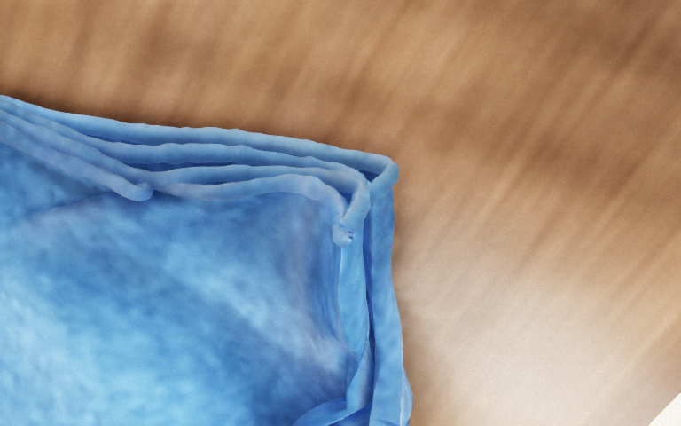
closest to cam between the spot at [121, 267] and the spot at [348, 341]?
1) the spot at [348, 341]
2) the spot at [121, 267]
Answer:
1
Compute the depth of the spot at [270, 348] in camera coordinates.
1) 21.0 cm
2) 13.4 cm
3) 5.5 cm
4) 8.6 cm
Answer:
4
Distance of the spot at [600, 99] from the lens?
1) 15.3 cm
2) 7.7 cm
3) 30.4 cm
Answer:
2
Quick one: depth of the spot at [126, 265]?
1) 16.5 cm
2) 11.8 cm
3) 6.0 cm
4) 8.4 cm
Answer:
4
